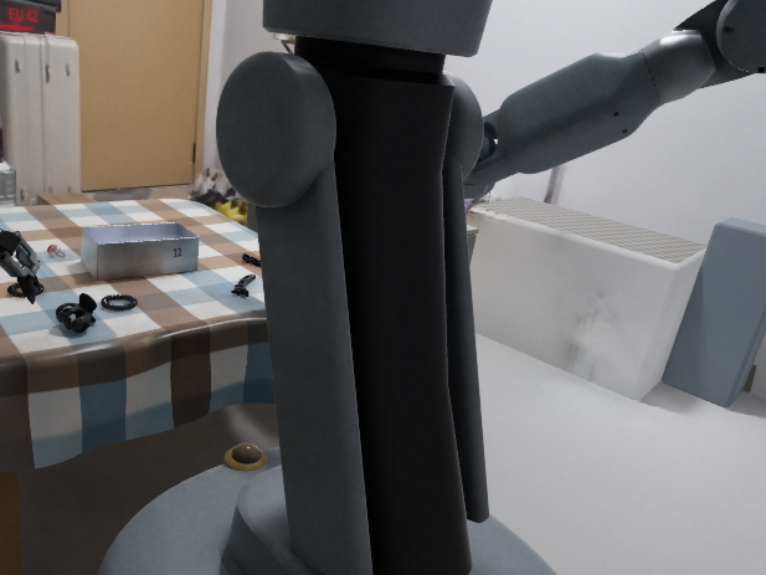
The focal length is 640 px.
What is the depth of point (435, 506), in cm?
65.6
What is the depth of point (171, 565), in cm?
74.5
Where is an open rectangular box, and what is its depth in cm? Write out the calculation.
Position in the image: (114, 247)
Opposite edges: (80, 254), (198, 248)
Span in pixels = sqrt((198 - 80)^2 + (254 - 248)^2) = 118 px
Actual span: about 20.5 cm
Depth = focal length * actual span / span in pixels = 640 * 20.5 / 118 = 111.2 cm
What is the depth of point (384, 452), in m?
0.626
